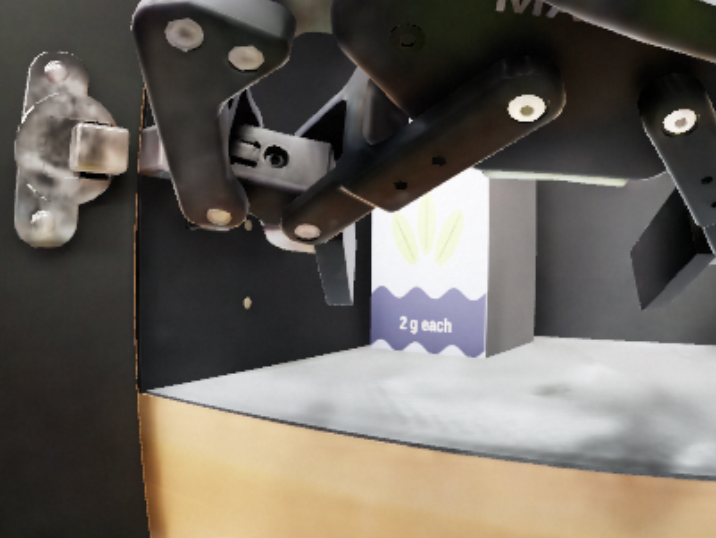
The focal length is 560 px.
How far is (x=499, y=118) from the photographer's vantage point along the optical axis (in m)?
0.079

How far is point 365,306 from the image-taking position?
315 mm

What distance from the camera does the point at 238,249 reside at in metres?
0.223

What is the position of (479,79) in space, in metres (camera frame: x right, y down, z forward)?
(0.018, -0.028, 0.078)

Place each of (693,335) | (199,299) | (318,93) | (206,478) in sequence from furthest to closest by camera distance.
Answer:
1. (693,335)
2. (318,93)
3. (199,299)
4. (206,478)

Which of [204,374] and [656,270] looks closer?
[656,270]

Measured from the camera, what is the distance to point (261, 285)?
23.6cm

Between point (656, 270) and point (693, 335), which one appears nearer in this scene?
point (656, 270)

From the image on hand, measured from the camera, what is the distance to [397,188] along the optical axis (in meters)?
0.097

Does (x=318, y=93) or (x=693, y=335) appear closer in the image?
(x=318, y=93)

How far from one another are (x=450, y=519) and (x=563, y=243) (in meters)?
0.281

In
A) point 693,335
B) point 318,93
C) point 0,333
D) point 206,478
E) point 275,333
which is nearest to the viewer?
point 0,333

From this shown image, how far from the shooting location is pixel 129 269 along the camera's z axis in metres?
0.167

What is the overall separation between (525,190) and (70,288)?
0.846 feet

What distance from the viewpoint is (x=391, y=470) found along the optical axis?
131 mm

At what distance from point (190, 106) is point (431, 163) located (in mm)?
40

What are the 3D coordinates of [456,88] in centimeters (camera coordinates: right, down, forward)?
(1.5, -2.8, 8.3)

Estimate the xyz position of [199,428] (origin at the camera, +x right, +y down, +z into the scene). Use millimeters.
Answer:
(-50, 49, 164)

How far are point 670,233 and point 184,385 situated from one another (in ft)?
0.546

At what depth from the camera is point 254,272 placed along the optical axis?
23.2cm

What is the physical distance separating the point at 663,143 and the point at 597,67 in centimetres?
1.7

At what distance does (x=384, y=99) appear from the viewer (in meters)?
0.109
